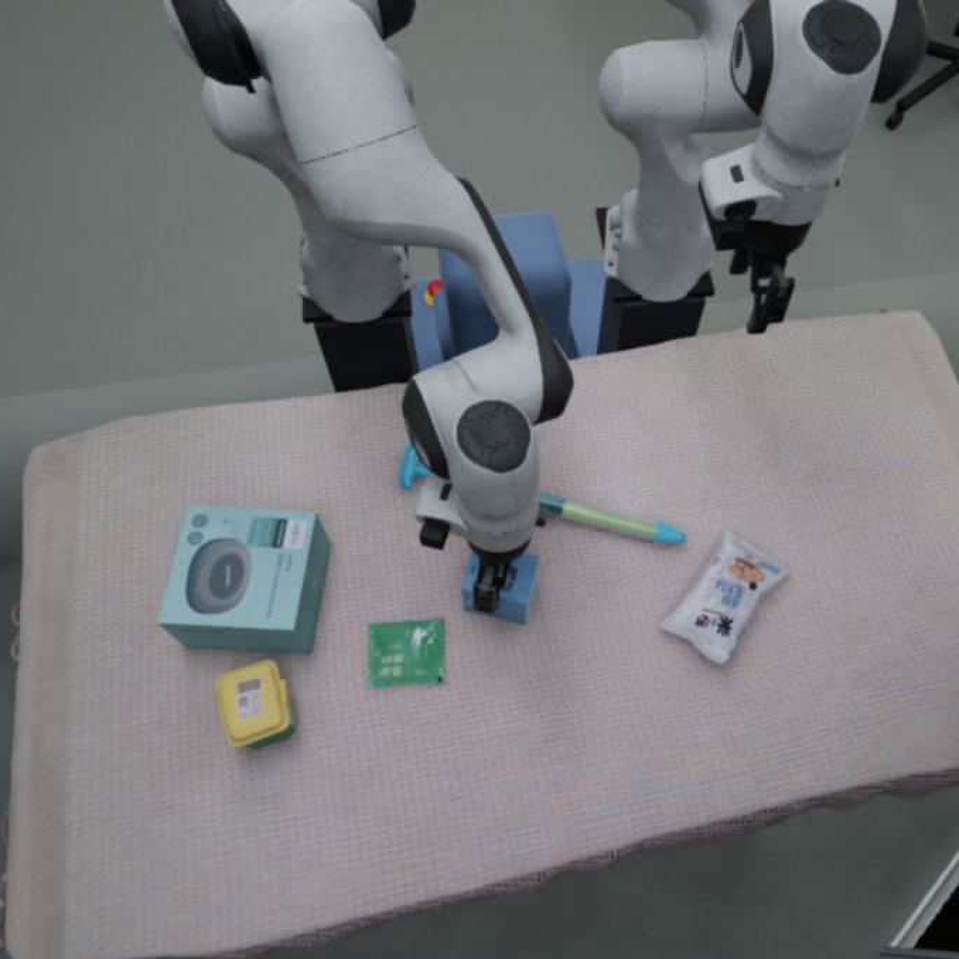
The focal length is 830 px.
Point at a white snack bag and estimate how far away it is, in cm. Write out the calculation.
Position in the image: (743, 582)
Opposite edges: (696, 578), (750, 616)
Size in pixels = √((750 - 696)² + (616 - 578)²) = 66 px
Real size ≈ 9.0 cm
Depth = focal length · real size / size in pixels = 830 · 9.0 / 66 = 113.2 cm
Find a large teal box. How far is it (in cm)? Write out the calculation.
Position in the image: (253, 553)
Opposite edges: (240, 650), (248, 507)
Size in pixels = √((248 - 240)² + (650 - 507)²) = 143 px
Real size ≈ 18.3 cm
Depth = focal length · real size / size in pixels = 830 · 18.3 / 143 = 106.2 cm
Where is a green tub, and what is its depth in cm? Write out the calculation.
Position in the image: (251, 713)
Opposite edges: (243, 666), (267, 745)
Size in pixels = √((267 - 243)² + (745 - 666)²) = 83 px
Real size ≈ 10.1 cm
Depth = focal length · real size / size in pixels = 830 · 10.1 / 83 = 101.0 cm
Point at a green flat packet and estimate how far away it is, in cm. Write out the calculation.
Position in the image: (402, 647)
Opposite edges: (367, 655), (445, 650)
Size in pixels = √((445 - 367)² + (655 - 650)²) = 78 px
Real size ≈ 10.1 cm
Depth = focal length · real size / size in pixels = 830 · 10.1 / 78 = 107.5 cm
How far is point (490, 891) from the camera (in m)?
1.05
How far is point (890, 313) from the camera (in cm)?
140.3
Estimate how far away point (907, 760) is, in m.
1.08
